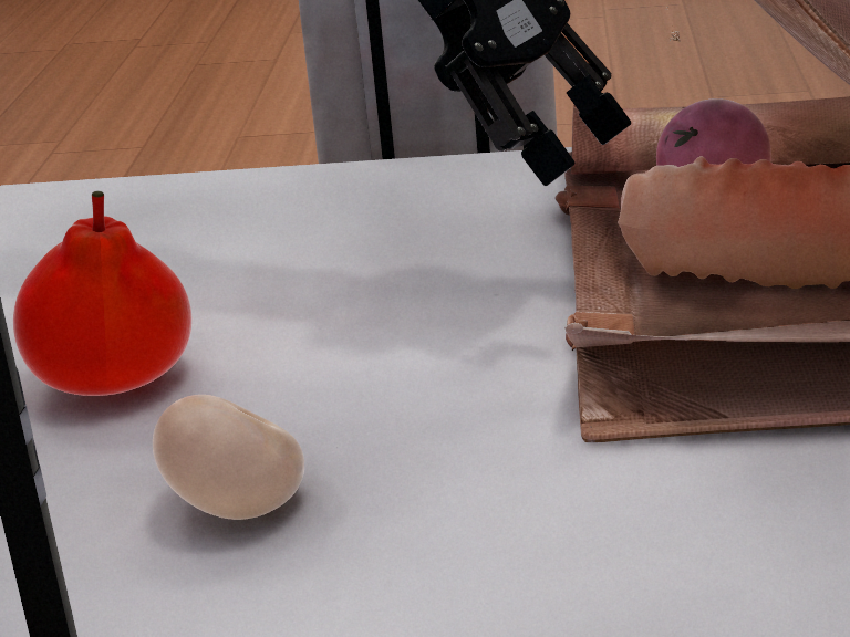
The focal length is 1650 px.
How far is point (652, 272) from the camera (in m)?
0.85
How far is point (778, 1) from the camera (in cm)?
68.2
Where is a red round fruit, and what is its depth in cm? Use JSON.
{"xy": [71, 329], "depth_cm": 76.4}
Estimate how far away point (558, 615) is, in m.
0.61
